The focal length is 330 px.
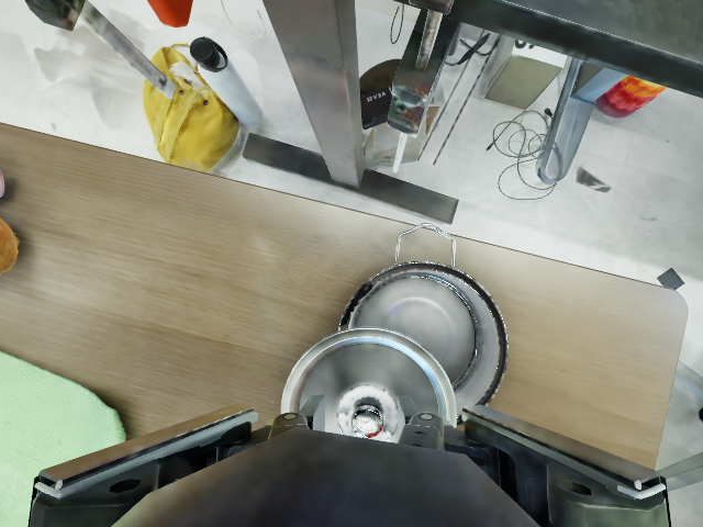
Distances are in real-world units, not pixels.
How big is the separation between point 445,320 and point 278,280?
0.115m

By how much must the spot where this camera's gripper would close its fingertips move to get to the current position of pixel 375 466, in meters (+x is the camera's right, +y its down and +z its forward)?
(-0.003, -0.055, -0.130)

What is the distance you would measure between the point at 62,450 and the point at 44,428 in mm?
18

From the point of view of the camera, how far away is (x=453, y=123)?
91.4cm

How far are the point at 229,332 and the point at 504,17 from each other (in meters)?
0.236

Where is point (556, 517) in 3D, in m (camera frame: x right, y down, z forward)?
(0.044, 0.055, 0.068)

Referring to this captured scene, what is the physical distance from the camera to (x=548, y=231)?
0.885 metres

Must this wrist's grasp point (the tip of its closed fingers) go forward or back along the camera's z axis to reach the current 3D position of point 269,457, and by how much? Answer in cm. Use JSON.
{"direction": "back", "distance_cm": 13.0}

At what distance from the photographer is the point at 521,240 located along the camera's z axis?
890mm

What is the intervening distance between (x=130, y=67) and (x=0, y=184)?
1000 mm

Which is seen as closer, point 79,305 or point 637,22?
point 637,22

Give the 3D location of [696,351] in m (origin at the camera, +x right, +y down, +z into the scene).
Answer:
(0.963, 0.245, 0.847)

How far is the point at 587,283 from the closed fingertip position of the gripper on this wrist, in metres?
0.173

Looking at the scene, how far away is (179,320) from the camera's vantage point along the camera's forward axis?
0.740ft

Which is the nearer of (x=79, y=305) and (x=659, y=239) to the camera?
(x=79, y=305)

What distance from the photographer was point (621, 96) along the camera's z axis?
0.811 meters

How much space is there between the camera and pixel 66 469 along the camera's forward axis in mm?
76

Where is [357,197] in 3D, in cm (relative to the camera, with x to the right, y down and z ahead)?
(2.2, -18.9, 92.5)

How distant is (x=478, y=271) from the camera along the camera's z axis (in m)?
0.215

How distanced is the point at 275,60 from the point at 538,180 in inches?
32.67

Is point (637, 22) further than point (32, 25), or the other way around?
point (32, 25)

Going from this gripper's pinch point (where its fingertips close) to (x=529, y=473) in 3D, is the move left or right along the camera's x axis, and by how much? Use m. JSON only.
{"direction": "right", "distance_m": 0.044}

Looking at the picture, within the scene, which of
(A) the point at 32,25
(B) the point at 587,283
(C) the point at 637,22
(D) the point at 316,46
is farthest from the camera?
(A) the point at 32,25

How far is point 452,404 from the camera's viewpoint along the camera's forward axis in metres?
0.176

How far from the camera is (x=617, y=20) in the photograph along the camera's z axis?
141mm

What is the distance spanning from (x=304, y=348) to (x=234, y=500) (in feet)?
0.646

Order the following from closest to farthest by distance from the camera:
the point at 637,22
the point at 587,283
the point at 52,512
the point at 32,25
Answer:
1. the point at 52,512
2. the point at 637,22
3. the point at 587,283
4. the point at 32,25
